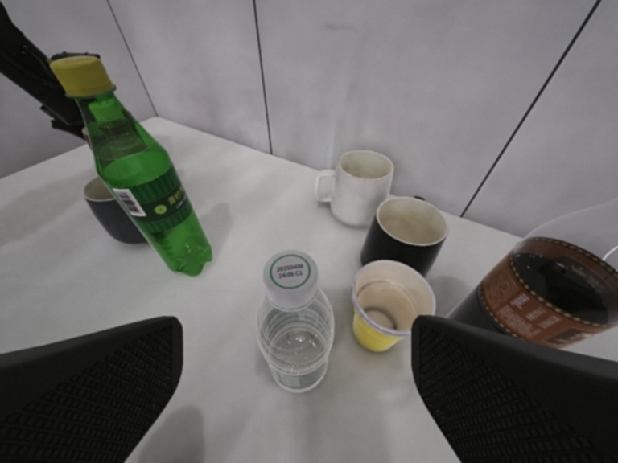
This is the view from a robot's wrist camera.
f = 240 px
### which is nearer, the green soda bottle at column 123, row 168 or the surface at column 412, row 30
The closer one is the green soda bottle at column 123, row 168.

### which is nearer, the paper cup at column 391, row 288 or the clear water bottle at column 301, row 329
The closer one is the clear water bottle.

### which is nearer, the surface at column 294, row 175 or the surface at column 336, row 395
The closer one is the surface at column 336, row 395.

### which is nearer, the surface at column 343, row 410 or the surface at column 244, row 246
The closer one is the surface at column 343, row 410.

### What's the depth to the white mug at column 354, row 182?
It's 34.4 cm away.

